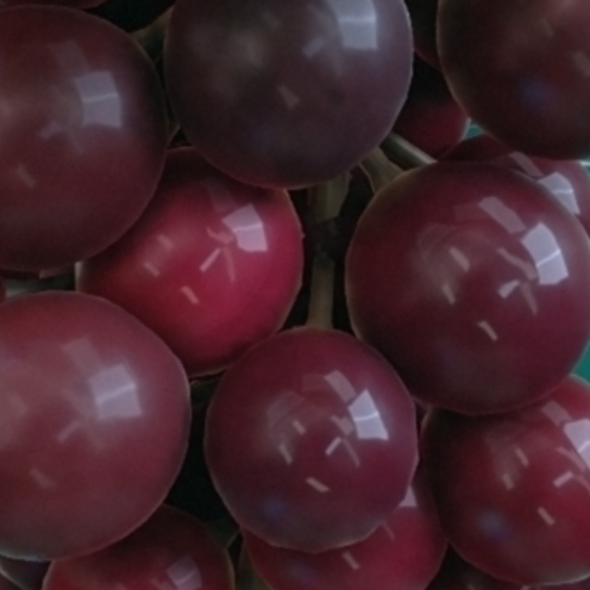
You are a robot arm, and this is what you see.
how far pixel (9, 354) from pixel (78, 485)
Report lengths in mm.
10 millimeters

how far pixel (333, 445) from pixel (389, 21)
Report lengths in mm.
28 millimeters

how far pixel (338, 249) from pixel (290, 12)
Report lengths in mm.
24 millimeters

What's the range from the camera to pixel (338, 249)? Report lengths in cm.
8.9 centimeters

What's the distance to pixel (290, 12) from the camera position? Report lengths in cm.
7.0 centimeters

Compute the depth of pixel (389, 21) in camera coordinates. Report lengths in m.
0.073 meters

